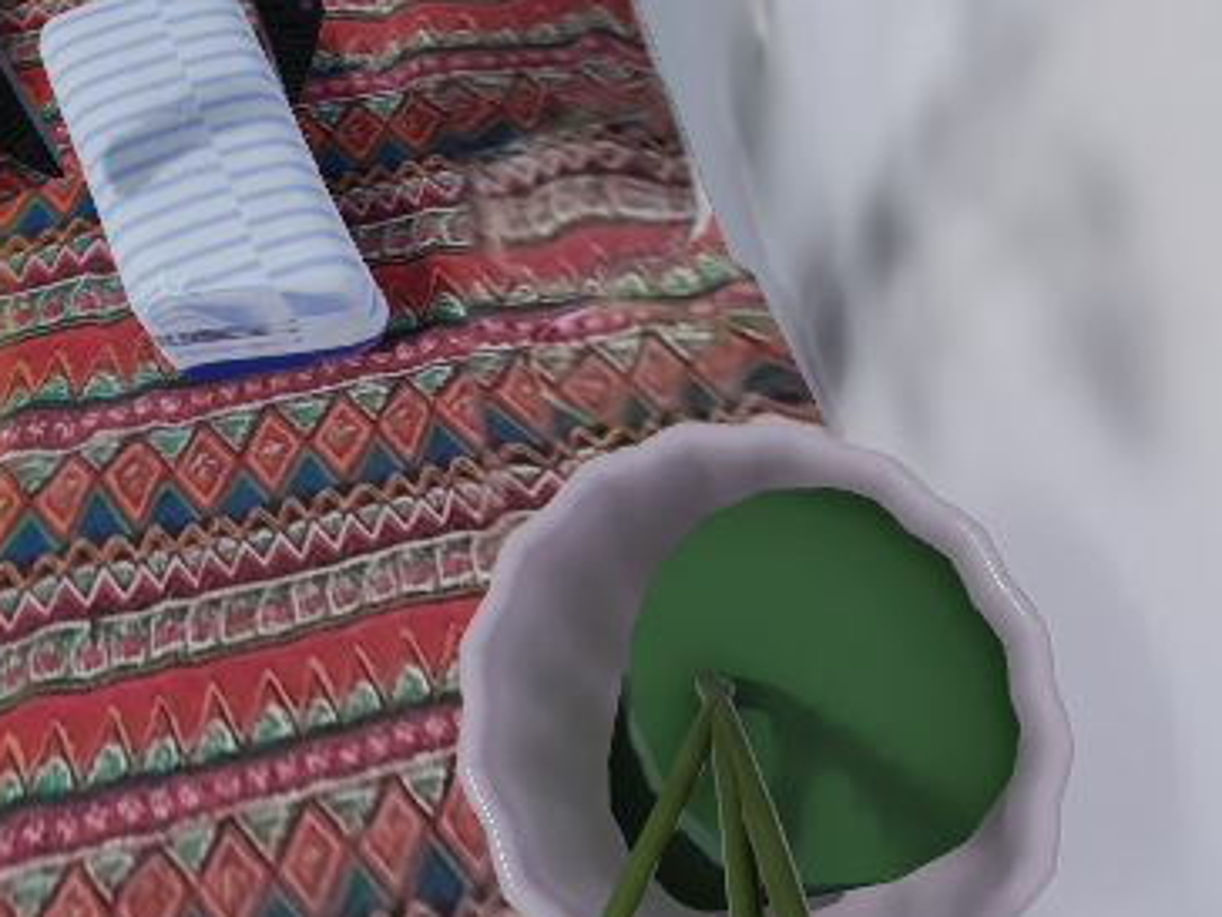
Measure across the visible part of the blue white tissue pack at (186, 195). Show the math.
Physical size ≈ 11.1 cm
Endpoints: (104, 235), (304, 138)
Size in the image = sqrt((304 - 104)^2 + (235 - 138)^2) = 222 px
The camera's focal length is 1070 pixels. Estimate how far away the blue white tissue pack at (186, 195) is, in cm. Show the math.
Depth = focal length * physical size / size in the image = 1070 * 11.1 / 222 = 53.5 cm
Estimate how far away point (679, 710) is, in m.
0.256
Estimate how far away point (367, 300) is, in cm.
54.3
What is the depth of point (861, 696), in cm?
25.8
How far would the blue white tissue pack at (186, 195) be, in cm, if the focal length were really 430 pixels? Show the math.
Depth = focal length * physical size / size in the image = 430 * 11.1 / 222 = 21.5 cm
